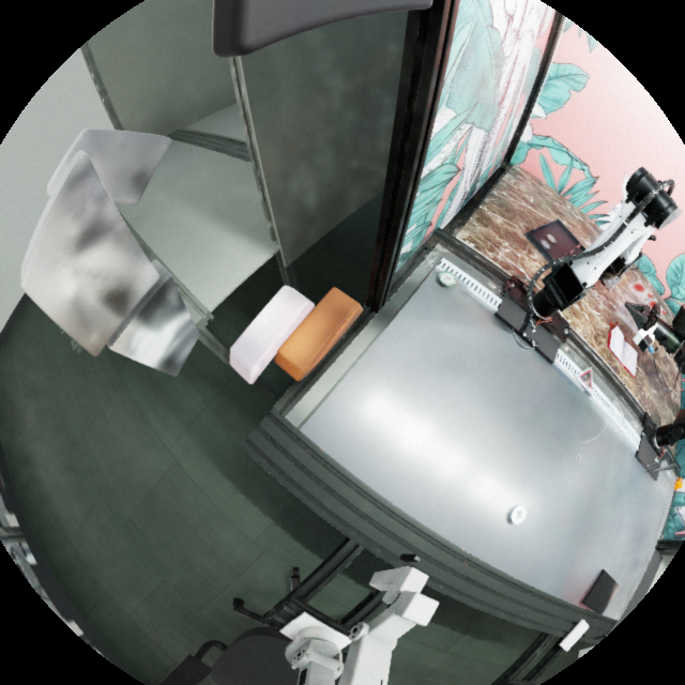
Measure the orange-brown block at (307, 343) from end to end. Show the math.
Actual size: about 16.6 cm
Opposite edges: (284, 370), (349, 297)
Apparent size = sqrt((349 - 284)^2 + (370 - 297)^2) = 98 px
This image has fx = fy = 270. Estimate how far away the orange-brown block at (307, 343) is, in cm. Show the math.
Depth = focal length * actual size / apparent size = 270 * 16.6 / 98 = 45.7 cm
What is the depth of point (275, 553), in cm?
92.3
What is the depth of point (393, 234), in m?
0.325
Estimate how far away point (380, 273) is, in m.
0.425
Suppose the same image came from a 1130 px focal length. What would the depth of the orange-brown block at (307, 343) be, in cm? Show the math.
Depth = focal length * actual size / apparent size = 1130 * 16.6 / 98 = 191.4 cm
